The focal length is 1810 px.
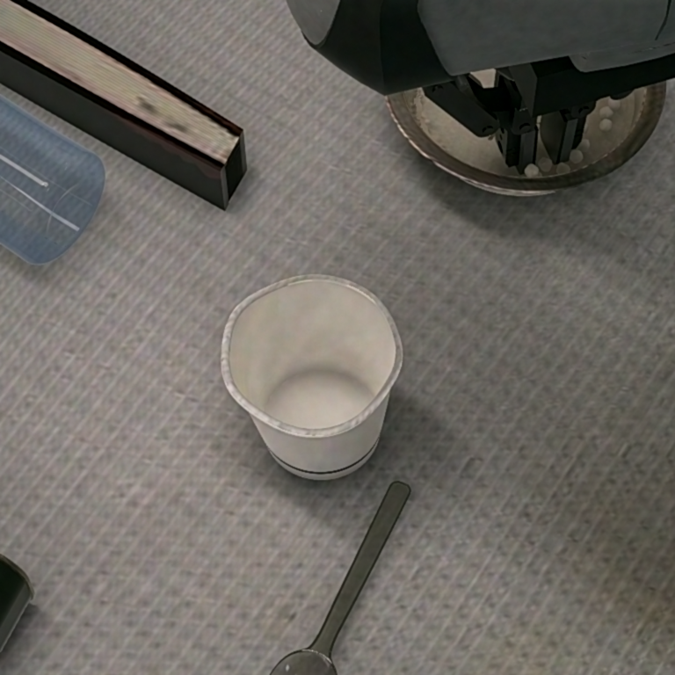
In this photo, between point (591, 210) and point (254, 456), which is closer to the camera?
point (254, 456)

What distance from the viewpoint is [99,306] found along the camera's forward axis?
849mm

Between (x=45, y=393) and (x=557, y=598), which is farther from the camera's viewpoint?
(x=45, y=393)

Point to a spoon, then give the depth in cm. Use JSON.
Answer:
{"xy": [359, 569], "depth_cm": 77.9}

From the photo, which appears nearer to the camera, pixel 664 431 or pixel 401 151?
pixel 664 431

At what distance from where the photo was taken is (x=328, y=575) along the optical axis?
78.3 centimetres

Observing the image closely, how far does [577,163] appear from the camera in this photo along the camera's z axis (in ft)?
2.82

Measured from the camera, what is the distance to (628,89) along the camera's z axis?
693 mm

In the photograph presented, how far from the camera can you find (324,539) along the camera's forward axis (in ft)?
2.60

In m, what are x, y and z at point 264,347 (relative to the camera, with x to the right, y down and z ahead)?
(-0.032, 0.004, 0.791)

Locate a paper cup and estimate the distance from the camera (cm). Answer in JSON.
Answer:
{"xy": [309, 346], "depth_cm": 80.8}

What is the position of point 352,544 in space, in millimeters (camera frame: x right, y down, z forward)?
(6, 90, 790)

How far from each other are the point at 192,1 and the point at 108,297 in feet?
0.59

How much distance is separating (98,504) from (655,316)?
0.27 metres

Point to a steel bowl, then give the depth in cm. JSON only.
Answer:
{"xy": [641, 121], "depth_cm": 85.2}

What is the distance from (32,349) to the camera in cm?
83.8

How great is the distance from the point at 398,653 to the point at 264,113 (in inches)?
11.31

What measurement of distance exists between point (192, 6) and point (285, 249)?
156 mm

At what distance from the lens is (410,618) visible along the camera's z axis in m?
0.77

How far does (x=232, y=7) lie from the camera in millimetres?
935
